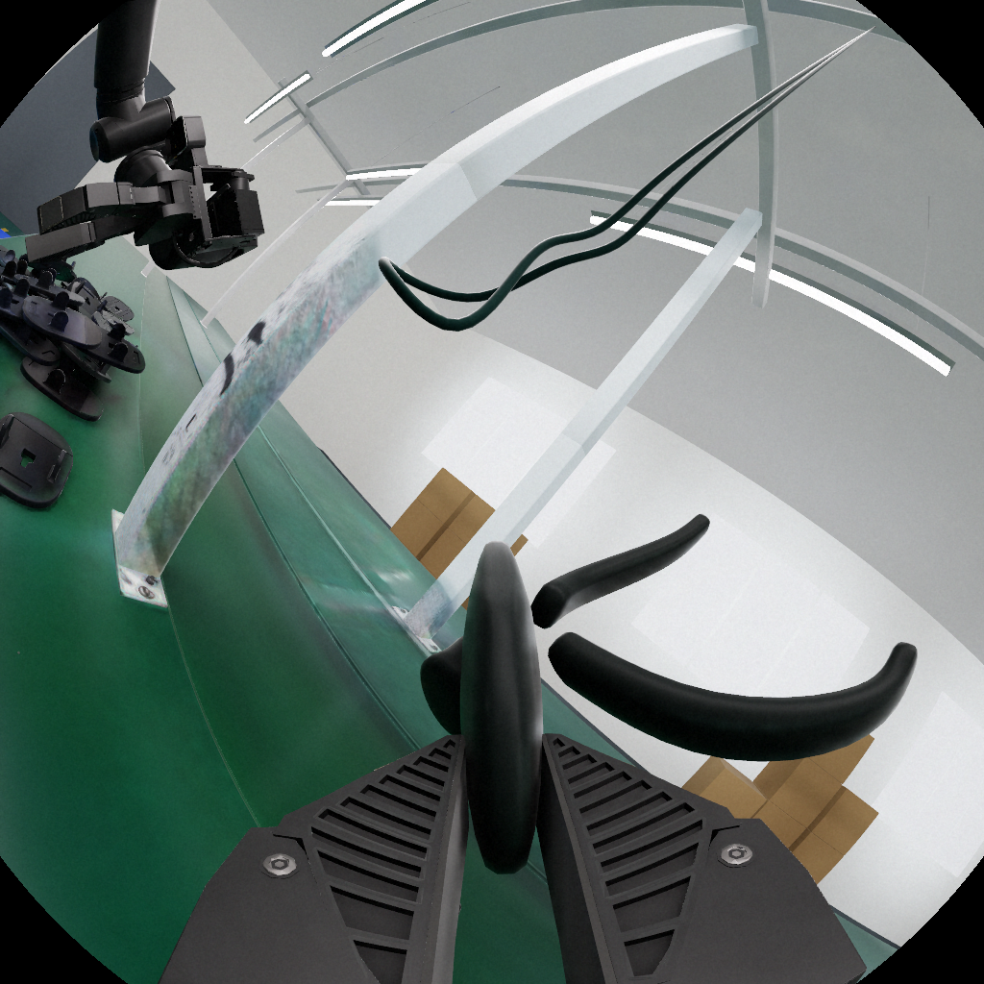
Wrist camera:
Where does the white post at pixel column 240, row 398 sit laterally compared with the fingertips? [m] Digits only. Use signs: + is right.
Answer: -0.174
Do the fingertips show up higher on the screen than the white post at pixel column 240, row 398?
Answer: no
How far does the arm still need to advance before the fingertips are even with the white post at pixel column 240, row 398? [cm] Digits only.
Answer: 15.2
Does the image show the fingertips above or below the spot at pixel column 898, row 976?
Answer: above
